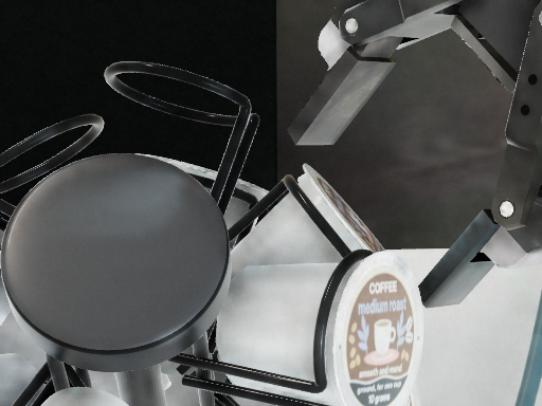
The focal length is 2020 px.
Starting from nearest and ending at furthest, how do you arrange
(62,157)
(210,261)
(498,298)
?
(210,261) → (62,157) → (498,298)

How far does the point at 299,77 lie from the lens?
2.06 metres

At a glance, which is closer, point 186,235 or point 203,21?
point 186,235

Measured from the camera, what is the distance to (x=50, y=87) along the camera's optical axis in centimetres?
205.0

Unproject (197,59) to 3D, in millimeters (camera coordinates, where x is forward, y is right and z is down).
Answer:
(2062, -75, -147)

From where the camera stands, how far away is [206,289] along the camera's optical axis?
56.3cm

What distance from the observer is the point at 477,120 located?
6.642 feet

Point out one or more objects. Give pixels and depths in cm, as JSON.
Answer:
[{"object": "black coffee pod carousel", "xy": [142, 229], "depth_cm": 57.2}]

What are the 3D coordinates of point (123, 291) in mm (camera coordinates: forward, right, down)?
(562, -41, 25)

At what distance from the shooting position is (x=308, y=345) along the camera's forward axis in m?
0.57

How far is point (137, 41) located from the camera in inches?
81.73

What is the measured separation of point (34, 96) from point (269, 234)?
1447 mm

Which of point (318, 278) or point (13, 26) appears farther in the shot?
point (13, 26)

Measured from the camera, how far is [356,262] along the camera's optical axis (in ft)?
1.88

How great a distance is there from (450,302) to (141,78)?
145.6 cm

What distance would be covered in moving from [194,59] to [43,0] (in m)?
0.18

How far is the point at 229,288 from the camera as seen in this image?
1.937ft

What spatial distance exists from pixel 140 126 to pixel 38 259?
4.785 feet
